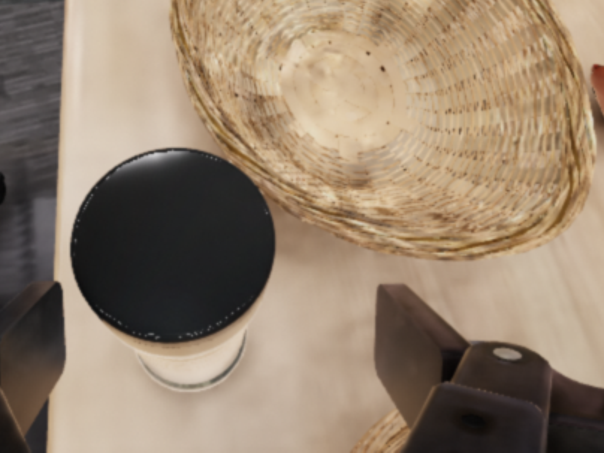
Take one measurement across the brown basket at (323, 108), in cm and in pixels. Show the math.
True size ≈ 17.3 cm
Opposite edges: (181, 70), (582, 70)
Size in the image = 582 − 181 = 401 px
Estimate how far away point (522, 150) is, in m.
0.244
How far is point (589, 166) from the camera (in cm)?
20.7
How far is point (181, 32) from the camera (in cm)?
25.4
